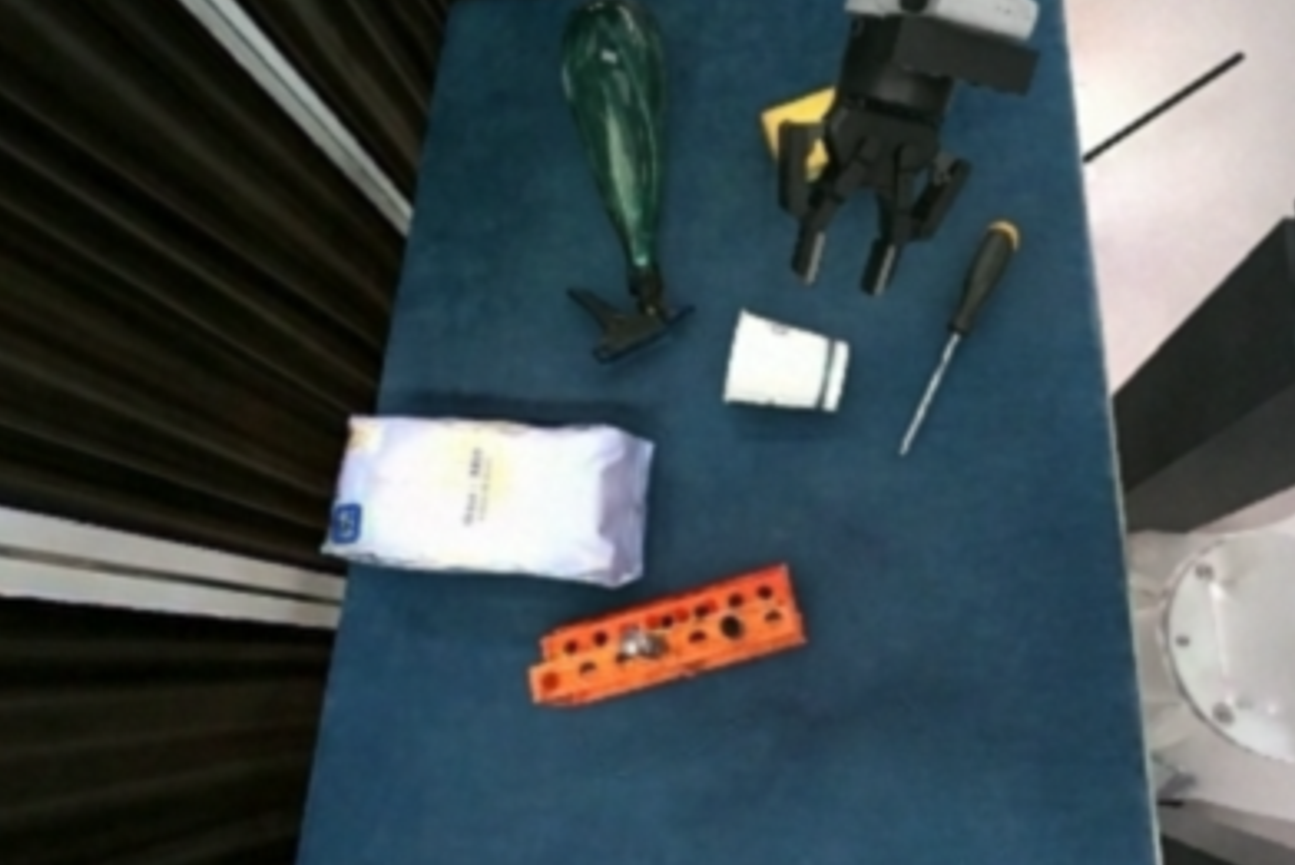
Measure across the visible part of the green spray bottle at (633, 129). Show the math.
Real size ≈ 7.3 cm
Edges: (579, 129), (664, 129)
Size in the image = 664 - 579 = 85 px
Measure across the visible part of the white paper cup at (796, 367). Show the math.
Real size ≈ 8.6 cm
Edges: (732, 355), (843, 376)
Size in the image = √((843 - 732)² + (376 - 355)²) = 113 px
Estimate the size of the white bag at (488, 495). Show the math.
Real size ≈ 25.0 cm
Edges: (338, 483), (645, 508)
Size in the image = √((645 - 338)² + (508 - 483)²) = 308 px
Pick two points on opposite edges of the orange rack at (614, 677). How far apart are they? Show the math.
Real size ≈ 18.2 cm
Edges: (530, 679), (794, 604)
Size in the image = √((794 - 530)² + (679 - 604)²) = 274 px
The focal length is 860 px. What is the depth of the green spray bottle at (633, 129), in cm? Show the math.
Depth = focal length · real size / size in the image = 860 · 7.3 / 85 = 73.9 cm
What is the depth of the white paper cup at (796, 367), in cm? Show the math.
Depth = focal length · real size / size in the image = 860 · 8.6 / 113 = 65.5 cm
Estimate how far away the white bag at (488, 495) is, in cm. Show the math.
Depth = focal length · real size / size in the image = 860 · 25.0 / 308 = 69.8 cm
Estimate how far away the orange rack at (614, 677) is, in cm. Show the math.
Depth = focal length · real size / size in the image = 860 · 18.2 / 274 = 57.1 cm
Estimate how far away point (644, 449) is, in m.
0.69
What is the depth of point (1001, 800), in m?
0.59
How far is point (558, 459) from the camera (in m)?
0.66
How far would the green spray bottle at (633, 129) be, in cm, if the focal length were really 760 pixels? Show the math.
Depth = focal length · real size / size in the image = 760 · 7.3 / 85 = 65.3 cm
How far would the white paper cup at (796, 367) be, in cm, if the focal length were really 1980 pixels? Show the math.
Depth = focal length · real size / size in the image = 1980 · 8.6 / 113 = 150.7 cm
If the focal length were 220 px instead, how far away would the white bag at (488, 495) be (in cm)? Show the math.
Depth = focal length · real size / size in the image = 220 · 25.0 / 308 = 17.9 cm
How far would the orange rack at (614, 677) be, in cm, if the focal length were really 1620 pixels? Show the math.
Depth = focal length · real size / size in the image = 1620 · 18.2 / 274 = 107.6 cm
